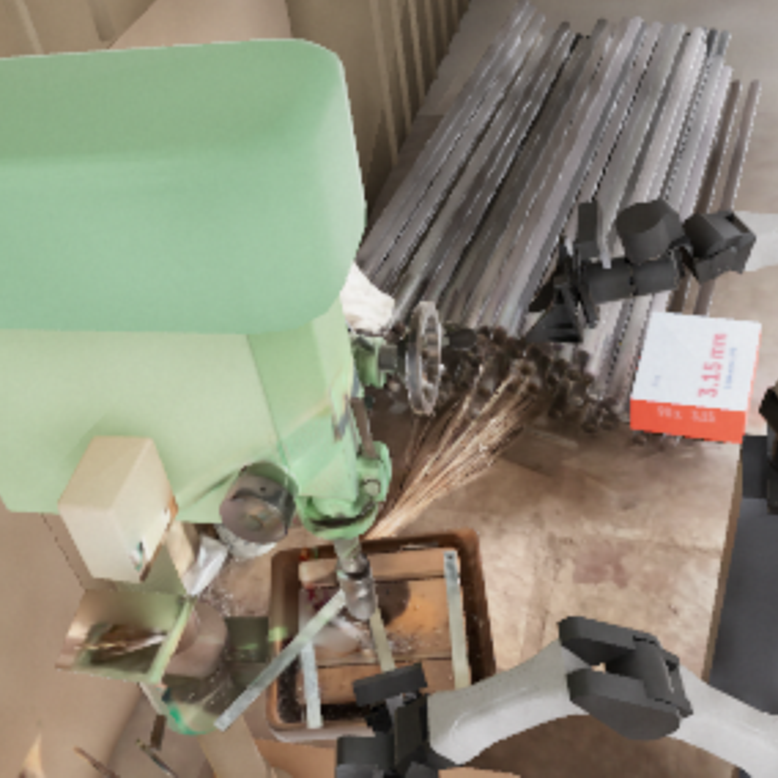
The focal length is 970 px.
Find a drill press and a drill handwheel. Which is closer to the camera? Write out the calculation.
Drill press: pixel (346, 546), depth: about 123.9 cm
Drill handwheel: pixel (412, 346), depth: about 111.6 cm
Compare the depths: 111.6 < 123.9
Closer: drill handwheel
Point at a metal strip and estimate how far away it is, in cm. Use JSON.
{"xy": [461, 639], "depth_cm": 142.9}
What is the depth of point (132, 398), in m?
1.091
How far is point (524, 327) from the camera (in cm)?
275.5
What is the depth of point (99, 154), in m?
0.803
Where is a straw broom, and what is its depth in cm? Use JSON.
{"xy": [458, 461], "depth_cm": 265.8}
